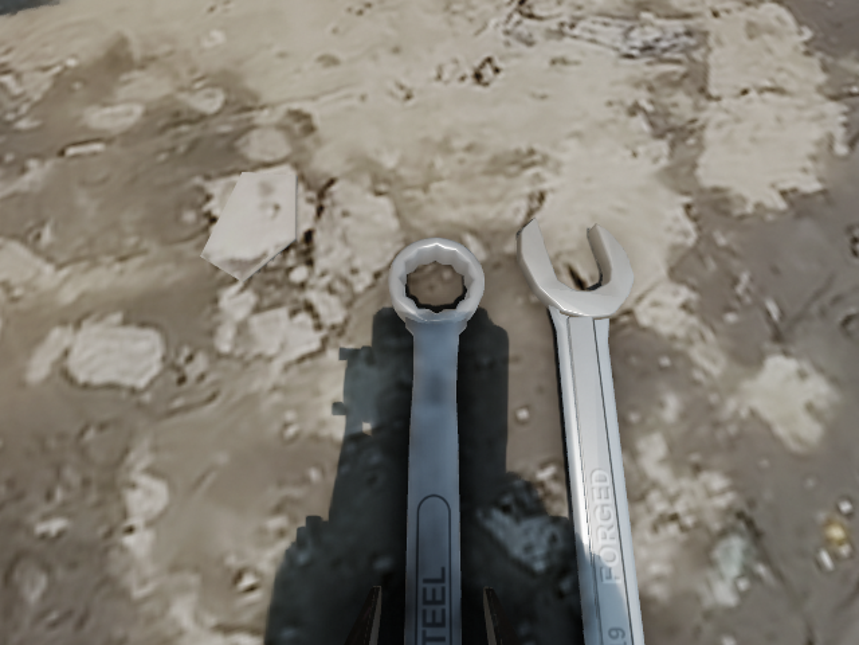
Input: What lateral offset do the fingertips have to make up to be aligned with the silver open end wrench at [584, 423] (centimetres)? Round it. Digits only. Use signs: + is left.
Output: -5
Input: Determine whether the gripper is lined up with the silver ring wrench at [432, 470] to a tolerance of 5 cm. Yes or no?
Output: yes
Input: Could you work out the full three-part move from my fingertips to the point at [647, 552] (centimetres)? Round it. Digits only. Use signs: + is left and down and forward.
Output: [-7, -1, 1]
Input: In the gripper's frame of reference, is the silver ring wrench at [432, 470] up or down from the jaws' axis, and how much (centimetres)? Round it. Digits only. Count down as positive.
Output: -3
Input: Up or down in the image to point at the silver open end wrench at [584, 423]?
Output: up
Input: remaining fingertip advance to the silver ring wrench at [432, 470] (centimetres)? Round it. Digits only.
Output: 1
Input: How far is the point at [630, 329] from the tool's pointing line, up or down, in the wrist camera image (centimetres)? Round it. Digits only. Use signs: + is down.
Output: -7
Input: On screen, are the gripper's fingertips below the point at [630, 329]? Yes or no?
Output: yes
